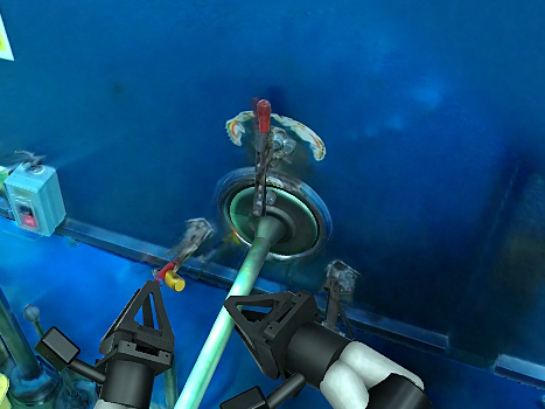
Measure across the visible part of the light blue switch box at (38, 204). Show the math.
Actual size ≈ 13.2 cm
Endpoints: (21, 150), (49, 236)
Size in the image = √((49 - 21)² + (236 - 150)²) = 90 px
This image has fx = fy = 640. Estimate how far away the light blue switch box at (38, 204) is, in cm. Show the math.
Depth = focal length × actual size / size in the image = 640 × 13.2 / 90 = 93.9 cm
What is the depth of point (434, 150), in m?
0.643
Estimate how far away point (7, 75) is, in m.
0.829
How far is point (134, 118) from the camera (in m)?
0.788
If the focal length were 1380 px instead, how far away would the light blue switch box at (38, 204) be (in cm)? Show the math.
Depth = focal length × actual size / size in the image = 1380 × 13.2 / 90 = 202.4 cm
